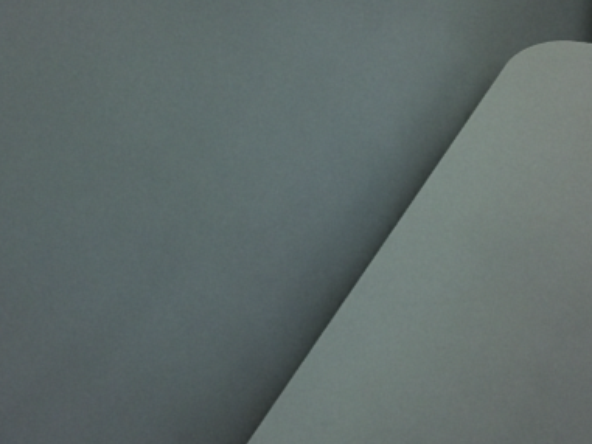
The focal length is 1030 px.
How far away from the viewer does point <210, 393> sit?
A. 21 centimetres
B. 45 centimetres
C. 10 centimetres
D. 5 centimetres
B
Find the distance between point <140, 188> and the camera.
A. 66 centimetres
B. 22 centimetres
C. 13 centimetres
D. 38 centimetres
D
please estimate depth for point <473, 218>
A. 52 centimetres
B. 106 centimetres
A
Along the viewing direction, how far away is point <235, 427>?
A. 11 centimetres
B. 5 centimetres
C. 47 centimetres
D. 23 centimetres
C
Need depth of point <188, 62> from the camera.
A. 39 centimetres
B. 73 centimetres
A
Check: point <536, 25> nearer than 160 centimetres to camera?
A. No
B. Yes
B
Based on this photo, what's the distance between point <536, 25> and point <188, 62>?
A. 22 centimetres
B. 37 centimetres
B
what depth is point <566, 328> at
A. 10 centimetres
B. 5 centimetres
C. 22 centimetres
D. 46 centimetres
D
